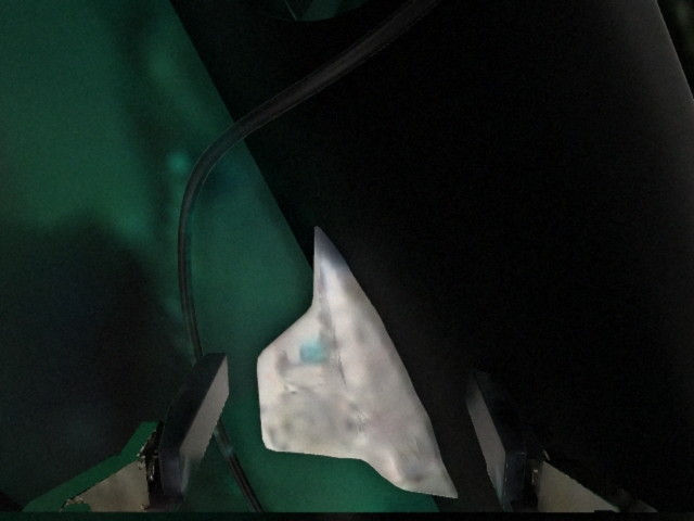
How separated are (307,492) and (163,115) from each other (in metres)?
0.17

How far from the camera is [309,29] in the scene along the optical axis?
0.13 metres

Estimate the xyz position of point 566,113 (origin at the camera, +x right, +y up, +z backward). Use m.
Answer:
(0.056, 0.038, -0.128)

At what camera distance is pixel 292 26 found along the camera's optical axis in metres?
0.14

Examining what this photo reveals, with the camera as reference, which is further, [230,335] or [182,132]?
[230,335]

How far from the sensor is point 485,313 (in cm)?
15.1

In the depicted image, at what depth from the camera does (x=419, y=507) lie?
232mm

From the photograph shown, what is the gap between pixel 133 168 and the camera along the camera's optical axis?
0.19 m

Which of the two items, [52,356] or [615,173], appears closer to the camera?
[615,173]

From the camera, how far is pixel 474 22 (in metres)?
0.12

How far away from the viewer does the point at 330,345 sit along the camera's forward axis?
0.19 m

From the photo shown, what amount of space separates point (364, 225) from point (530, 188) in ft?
0.17

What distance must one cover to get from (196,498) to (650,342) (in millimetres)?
199

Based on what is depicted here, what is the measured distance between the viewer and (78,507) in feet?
0.33

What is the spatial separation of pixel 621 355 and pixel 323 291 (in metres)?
0.10

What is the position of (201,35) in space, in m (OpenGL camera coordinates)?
(-0.051, 0.079, -0.176)
